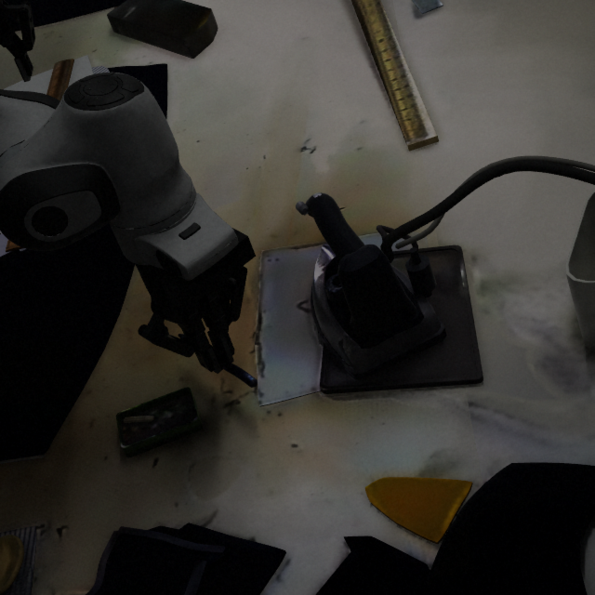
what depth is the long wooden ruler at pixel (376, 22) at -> 2.03 meters
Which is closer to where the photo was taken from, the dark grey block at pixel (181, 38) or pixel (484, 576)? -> pixel (484, 576)
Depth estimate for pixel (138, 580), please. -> 1.39 meters
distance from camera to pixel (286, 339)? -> 1.61 meters
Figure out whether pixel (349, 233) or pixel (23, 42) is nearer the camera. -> pixel (349, 233)
